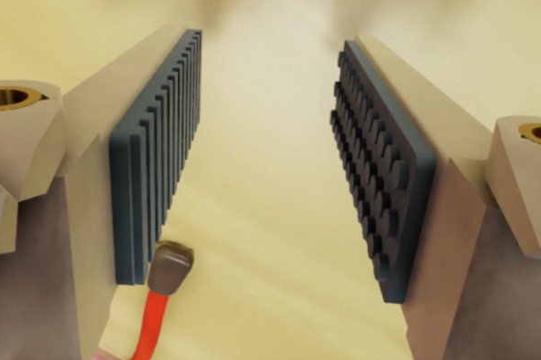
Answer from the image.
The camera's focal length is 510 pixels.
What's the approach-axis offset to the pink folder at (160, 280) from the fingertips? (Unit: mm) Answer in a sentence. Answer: The approach depth from the fingertips to the pink folder at (160, 280) is about 37 mm.
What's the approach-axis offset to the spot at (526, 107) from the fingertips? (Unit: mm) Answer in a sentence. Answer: The approach depth from the fingertips to the spot at (526, 107) is about 35 mm.
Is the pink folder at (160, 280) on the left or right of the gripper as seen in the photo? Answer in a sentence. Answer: To bring the tool in line with the pink folder at (160, 280), nudge it left.
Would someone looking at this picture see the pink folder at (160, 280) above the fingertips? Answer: No.
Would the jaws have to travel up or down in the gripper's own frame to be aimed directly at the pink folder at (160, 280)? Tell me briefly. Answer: Go down.
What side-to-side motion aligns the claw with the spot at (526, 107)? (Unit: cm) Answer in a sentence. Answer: In the left-right direction, the spot at (526, 107) is displaced from the claw by 7.0 cm right.
